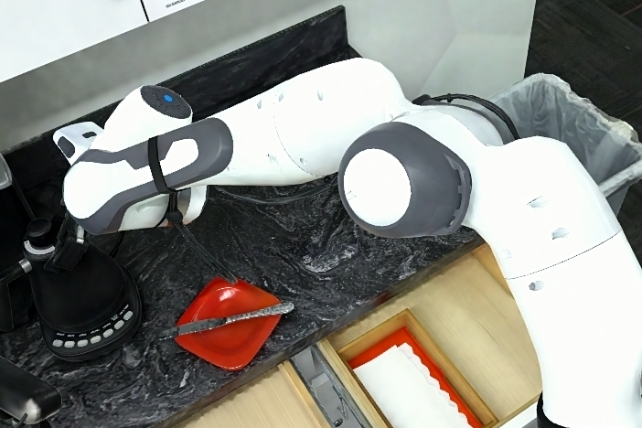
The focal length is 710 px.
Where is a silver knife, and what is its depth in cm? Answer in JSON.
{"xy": [187, 329], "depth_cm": 116.4}
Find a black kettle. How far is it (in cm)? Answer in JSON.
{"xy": [84, 287], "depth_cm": 111.2}
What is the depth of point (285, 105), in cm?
71.3
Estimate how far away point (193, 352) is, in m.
1.141
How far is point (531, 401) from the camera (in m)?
1.142
